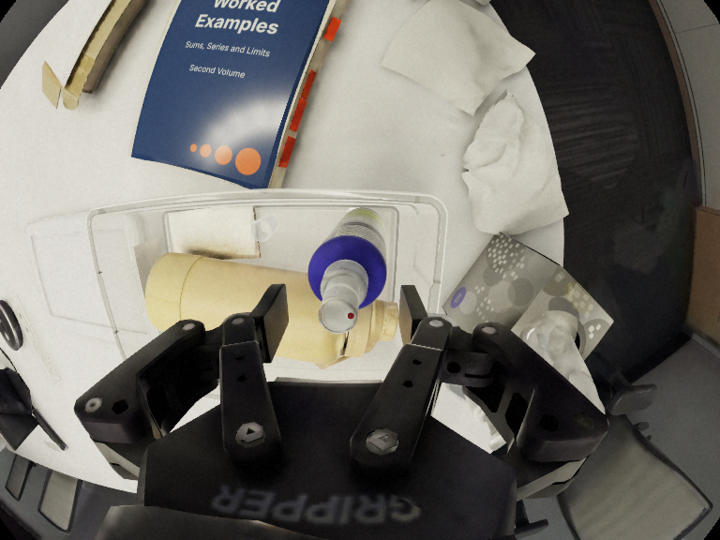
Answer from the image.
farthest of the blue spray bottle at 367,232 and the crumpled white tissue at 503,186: The crumpled white tissue.
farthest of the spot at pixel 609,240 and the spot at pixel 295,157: The spot at pixel 609,240.
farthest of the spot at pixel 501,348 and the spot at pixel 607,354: The spot at pixel 607,354.
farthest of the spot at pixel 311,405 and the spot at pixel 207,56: The spot at pixel 207,56.
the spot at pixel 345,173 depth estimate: 30.4 centimetres.
